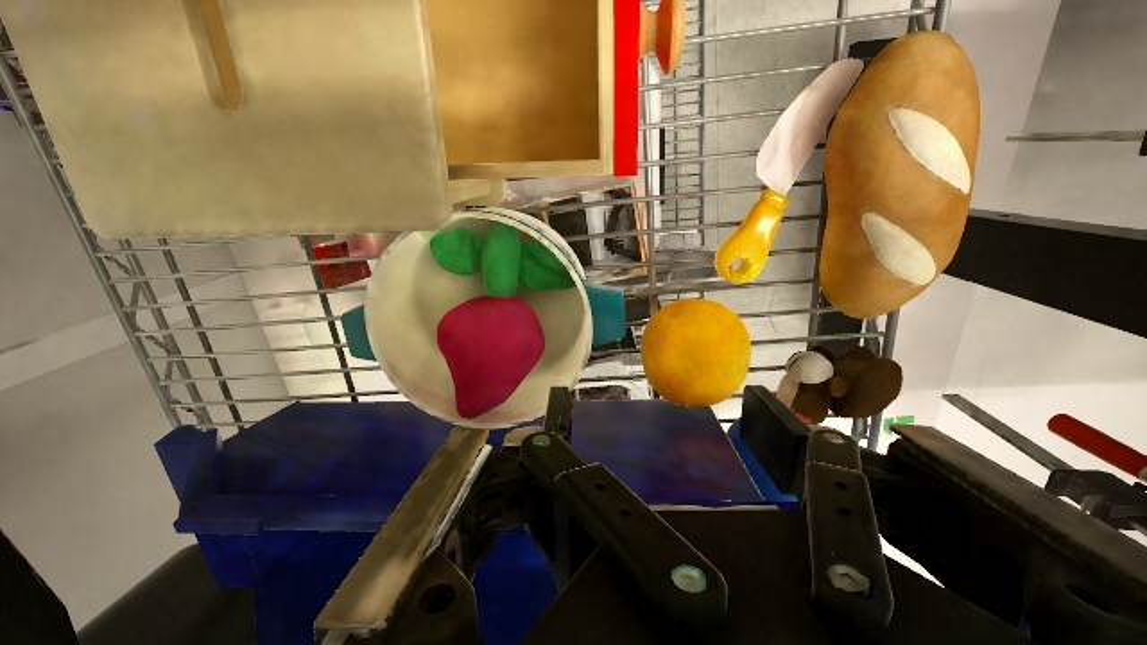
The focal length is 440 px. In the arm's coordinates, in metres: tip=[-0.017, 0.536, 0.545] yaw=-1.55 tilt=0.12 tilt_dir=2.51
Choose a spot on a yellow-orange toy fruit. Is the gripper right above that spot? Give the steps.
Yellow-orange toy fruit: at (678, 361)
Going straight down, the gripper lands at: (618, 225)
Error right in the image ≈ 0.021 m
Error up in the image ≈ -0.012 m
Image right, in the arm's axes = (cos(yaw), sin(yaw)) = (cos(-1.55), sin(-1.55)) = (0.021, -1.000)
Image up, in the arm's axes = (-sin(yaw), cos(yaw)) = (1.000, 0.021)
Move = error right * image right + error up * image up = 0.021 * (0.021, -1.000) + (-0.012) * (1.000, 0.021) = (-0.012, -0.021) m
Target = tip + move = (-0.017, 0.536) + (-0.012, -0.021) = (-0.029, 0.515) m
Length of the move = sqrt((-0.012)^2 + (-0.021)^2) = 0.024 m
Lined up (within 0.02 m)? 0.024 >= 0.02, so no
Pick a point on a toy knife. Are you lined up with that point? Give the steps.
Toy knife: at (778, 151)
Going straight down, the gripper lands at: (618, 225)
Error right in the image ≈ 0.077 m
Error up in the image ≈ 0.092 m
Image right, in the arm's axes = (cos(yaw), sin(yaw)) = (cos(-1.55), sin(-1.55)) = (0.021, -1.000)
Image up, in the arm's axes = (-sin(yaw), cos(yaw)) = (1.000, 0.021)
Move = error right * image right + error up * image up = 0.077 * (0.021, -1.000) + 0.092 * (1.000, 0.021) = (0.094, -0.075) m
Target = tip + move = (-0.017, 0.536) + (0.094, -0.075) = (0.077, 0.461) m
Length of the move = sqrt(0.094^2 + (-0.075)^2) = 0.120 m
Lined up (within 0.02 m)? 0.120 >= 0.02, so no
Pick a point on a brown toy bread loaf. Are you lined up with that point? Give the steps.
Brown toy bread loaf: at (893, 189)
Going straight down, the gripper lands at: (618, 225)
Error right in the image ≈ 0.116 m
Error up in the image ≈ 0.076 m
Image right, in the arm's axes = (cos(yaw), sin(yaw)) = (cos(-1.55), sin(-1.55)) = (0.021, -1.000)
Image up, in the arm's axes = (-sin(yaw), cos(yaw)) = (1.000, 0.021)
Move = error right * image right + error up * image up = 0.116 * (0.021, -1.000) + 0.076 * (1.000, 0.021) = (0.078, -0.114) m
Target = tip + move = (-0.017, 0.536) + (0.078, -0.114) = (0.061, 0.422) m
Length of the move = sqrt(0.078^2 + (-0.114)^2) = 0.138 m
Lined up (within 0.02 m)? 0.138 >= 0.02, so no
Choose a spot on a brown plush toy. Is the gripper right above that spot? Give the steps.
Brown plush toy: at (853, 391)
Going straight down, the gripper lands at: (618, 225)
Error right in the image ≈ 0.128 m
Error up in the image ≈ -0.039 m
Image right, in the arm's axes = (cos(yaw), sin(yaw)) = (cos(-1.55), sin(-1.55)) = (0.021, -1.000)
Image up, in the arm's axes = (-sin(yaw), cos(yaw)) = (1.000, 0.021)
Move = error right * image right + error up * image up = 0.128 * (0.021, -1.000) + (-0.039) * (1.000, 0.021) = (-0.036, -0.129) m
Target = tip + move = (-0.017, 0.536) + (-0.036, -0.129) = (-0.053, 0.407) m
Length of the move = sqrt((-0.036)^2 + (-0.129)^2) = 0.134 m
Lined up (within 0.02 m)? 0.134 >= 0.02, so no
